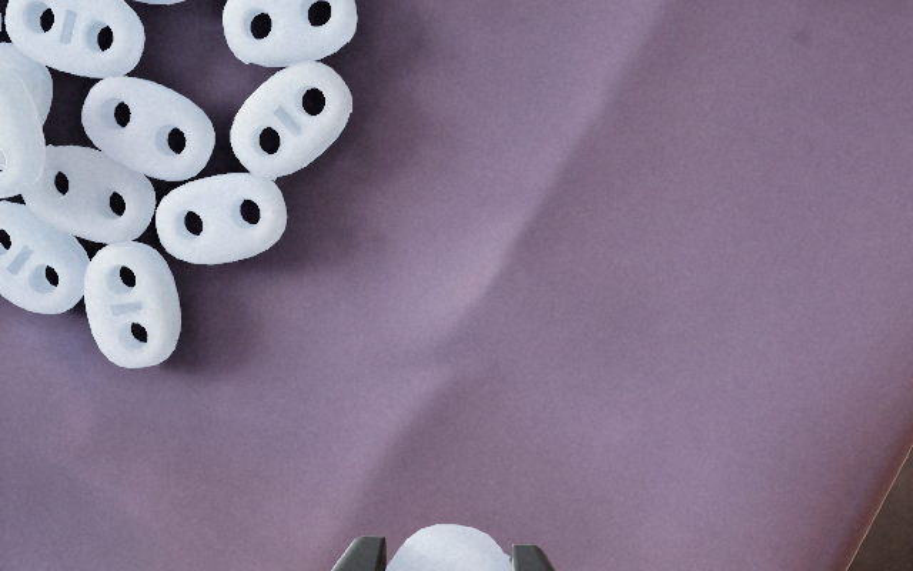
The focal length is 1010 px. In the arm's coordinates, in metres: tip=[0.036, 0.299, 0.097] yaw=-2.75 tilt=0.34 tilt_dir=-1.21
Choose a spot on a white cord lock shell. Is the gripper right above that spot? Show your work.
White cord lock shell: pixel (164, 103)
Where the gripper would land: (453, 395)
Gap right in the picture ≈ -0.051 m
Gap up in the picture ≈ 0.050 m
Picture right, in the arm's axes = (cos(yaw), sin(yaw)) = (cos(-2.75), sin(-2.75)) = (-0.924, -0.382)
Picture up, in the arm's axes = (-sin(yaw), cos(yaw)) = (0.382, -0.924)
Move = gap right × picture right + gap up × picture up = -0.051 × (-0.924, -0.382) + 0.050 × (0.382, -0.924) = (0.066, -0.027) m
Goal = tip + move = (0.036, 0.299) + (0.066, -0.027) = (0.102, 0.272) m
Distance to move = √(0.066² + (-0.027)²) = 0.071 m
Lined up (within 0.02 m)? 0.071 ≥ 0.02, so no
